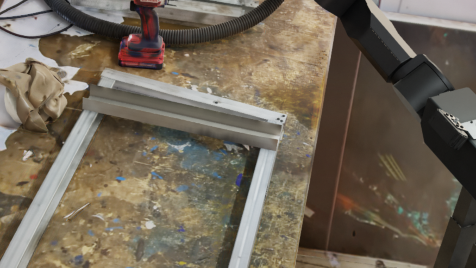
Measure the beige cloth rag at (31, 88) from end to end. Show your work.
Actual span ≈ 17.7 cm
Endpoints: (21, 62), (48, 131)
Span in the image = √((48 - 21)² + (131 - 62)²) = 74 px
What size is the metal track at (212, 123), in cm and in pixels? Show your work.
Actual span ≈ 44.6 cm
Endpoints: (89, 97), (279, 138)
Span in the image = √((279 - 89)² + (138 - 97)²) = 194 px
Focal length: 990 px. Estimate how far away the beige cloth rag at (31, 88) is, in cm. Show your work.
Distance = focal length × actual span / span in the image = 990 × 17.7 / 74 = 236.8 cm
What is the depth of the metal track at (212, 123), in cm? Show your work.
Distance = focal length × actual span / span in the image = 990 × 44.6 / 194 = 227.6 cm
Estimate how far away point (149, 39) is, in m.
2.431
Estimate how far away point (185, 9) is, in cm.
258.8
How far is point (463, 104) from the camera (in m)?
2.183
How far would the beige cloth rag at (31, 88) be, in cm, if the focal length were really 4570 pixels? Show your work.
Distance = focal length × actual span / span in the image = 4570 × 17.7 / 74 = 1093.1 cm
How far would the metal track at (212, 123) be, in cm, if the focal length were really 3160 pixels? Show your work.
Distance = focal length × actual span / span in the image = 3160 × 44.6 / 194 = 726.5 cm
